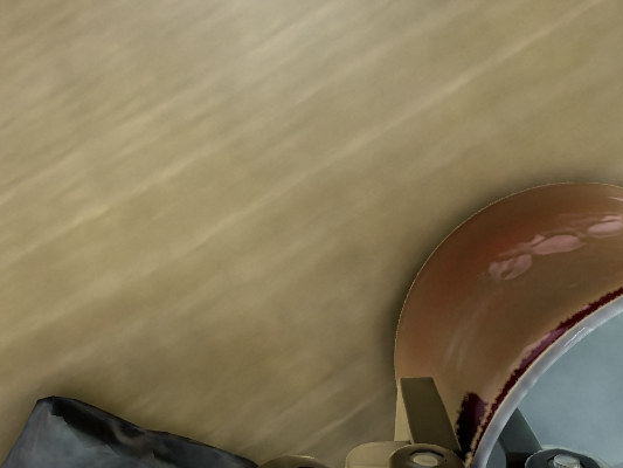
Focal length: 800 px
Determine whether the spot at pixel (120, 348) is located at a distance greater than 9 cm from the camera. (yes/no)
Yes
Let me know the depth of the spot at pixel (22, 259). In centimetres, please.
Looks like 21.6 cm.
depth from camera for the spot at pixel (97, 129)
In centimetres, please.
About 20.9 cm.
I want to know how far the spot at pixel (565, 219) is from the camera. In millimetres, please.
That's 184 mm.
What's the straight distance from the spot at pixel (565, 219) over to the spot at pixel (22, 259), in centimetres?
They're about 13.9 cm apart.
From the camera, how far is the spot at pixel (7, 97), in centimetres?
I'd say 20.7 cm.
